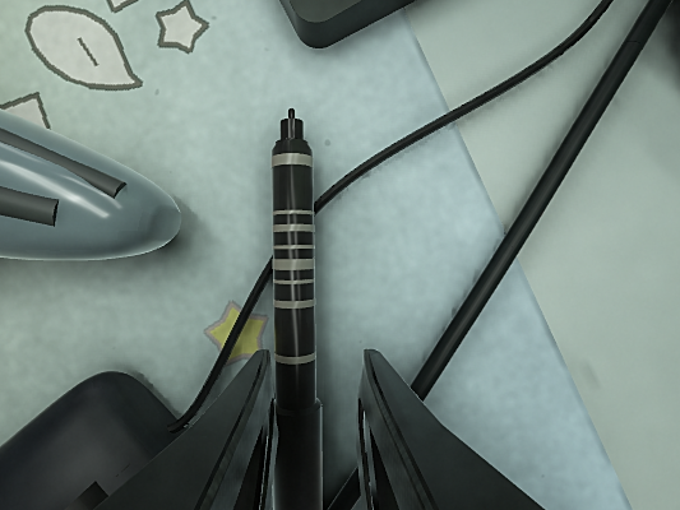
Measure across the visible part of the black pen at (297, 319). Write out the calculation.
True size ≈ 1.2 cm
Edges: (274, 320), (315, 319)
Size in the image = √((315 − 274)² + (320 − 319)²) = 41 px
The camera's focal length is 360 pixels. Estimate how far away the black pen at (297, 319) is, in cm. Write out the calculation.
Distance = focal length × true size ÷ size in the image = 360 × 1.2 ÷ 41 = 10.5 cm
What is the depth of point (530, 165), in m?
0.12
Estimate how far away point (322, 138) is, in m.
0.12
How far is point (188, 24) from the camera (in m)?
0.12
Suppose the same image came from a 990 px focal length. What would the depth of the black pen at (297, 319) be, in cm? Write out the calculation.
Distance = focal length × true size ÷ size in the image = 990 × 1.2 ÷ 41 = 29.0 cm
